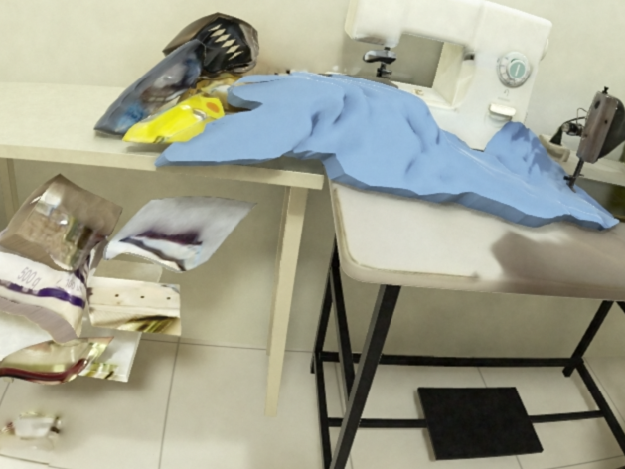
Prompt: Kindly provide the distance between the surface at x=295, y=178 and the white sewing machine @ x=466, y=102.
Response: Best guess: 14.8 inches.

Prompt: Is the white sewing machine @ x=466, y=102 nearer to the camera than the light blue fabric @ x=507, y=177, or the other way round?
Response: The light blue fabric is in front.

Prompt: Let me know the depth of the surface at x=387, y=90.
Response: 29.8 inches or so.

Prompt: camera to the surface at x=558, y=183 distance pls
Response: About 32.9 inches from the camera.

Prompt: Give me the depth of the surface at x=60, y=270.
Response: 30.6 inches.

